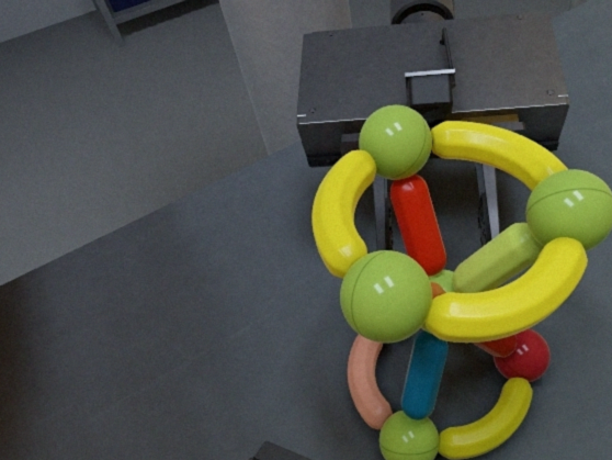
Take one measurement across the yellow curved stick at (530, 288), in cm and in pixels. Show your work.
Real size ≈ 6.5 cm
Endpoints: (435, 335), (587, 260)
Size in the image = sqrt((587 - 435)^2 + (335 - 260)^2) = 169 px
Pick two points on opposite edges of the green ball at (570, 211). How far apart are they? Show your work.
Real size ≈ 2.8 cm
Endpoints: (568, 237), (575, 169)
Size in the image = sqrt((575 - 568)^2 + (237 - 169)^2) = 68 px
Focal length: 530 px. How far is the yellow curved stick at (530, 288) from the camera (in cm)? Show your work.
Distance from the camera = focal length * real size / size in the image = 530 * 6.5 / 169 = 20.4 cm
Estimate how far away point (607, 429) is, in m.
0.312
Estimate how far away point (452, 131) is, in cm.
24.3
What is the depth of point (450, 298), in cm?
18.8
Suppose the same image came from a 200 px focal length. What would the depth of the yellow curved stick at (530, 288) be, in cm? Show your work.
Distance from the camera = focal length * real size / size in the image = 200 * 6.5 / 169 = 7.7 cm
